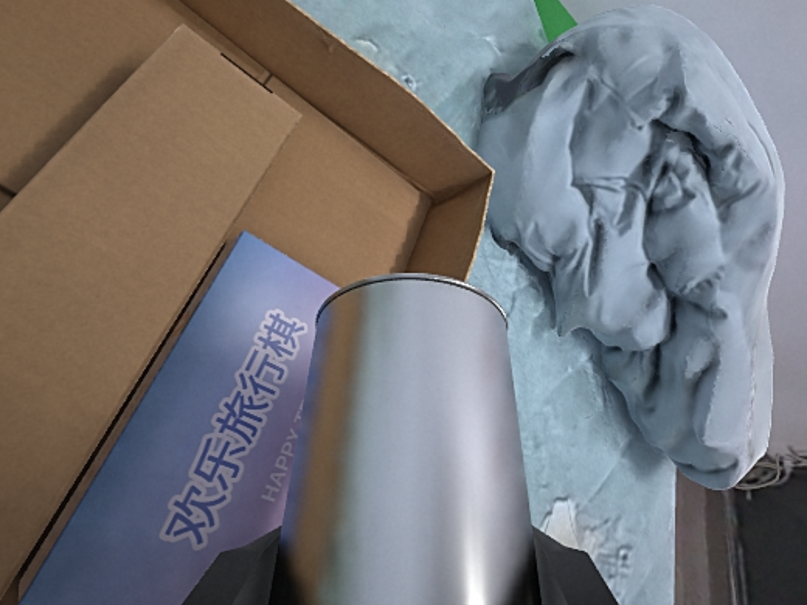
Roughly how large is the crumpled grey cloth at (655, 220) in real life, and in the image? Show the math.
Physical size ≈ 48.3 cm
Endpoints: (545, 46), (772, 403)
Size in pixels = √((772 - 545)² + (403 - 46)²) = 423 px
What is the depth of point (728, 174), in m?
0.458
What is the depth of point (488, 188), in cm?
36.4
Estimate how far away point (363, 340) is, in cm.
16.4
